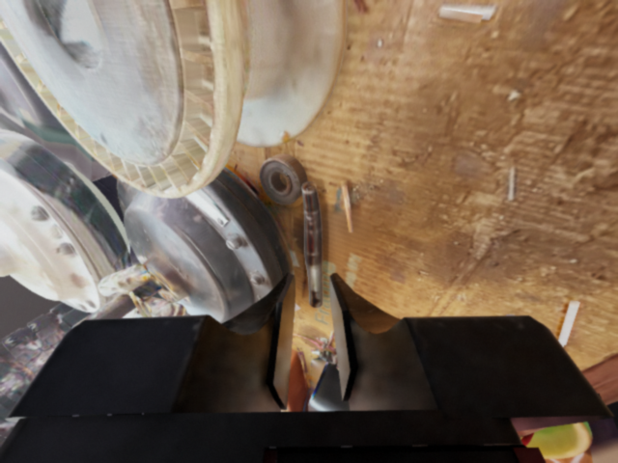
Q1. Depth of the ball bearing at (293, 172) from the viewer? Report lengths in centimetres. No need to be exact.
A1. 16

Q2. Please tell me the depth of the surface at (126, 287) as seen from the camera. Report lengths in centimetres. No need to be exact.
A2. 17

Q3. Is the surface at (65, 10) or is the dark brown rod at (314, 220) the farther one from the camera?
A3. dark brown rod at (314, 220)

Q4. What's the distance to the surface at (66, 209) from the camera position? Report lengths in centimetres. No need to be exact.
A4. 16

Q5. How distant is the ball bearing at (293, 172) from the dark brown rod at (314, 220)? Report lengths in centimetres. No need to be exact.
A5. 4

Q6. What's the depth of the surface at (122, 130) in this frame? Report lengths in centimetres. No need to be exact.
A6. 9

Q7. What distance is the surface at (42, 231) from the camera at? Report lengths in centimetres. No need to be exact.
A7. 17

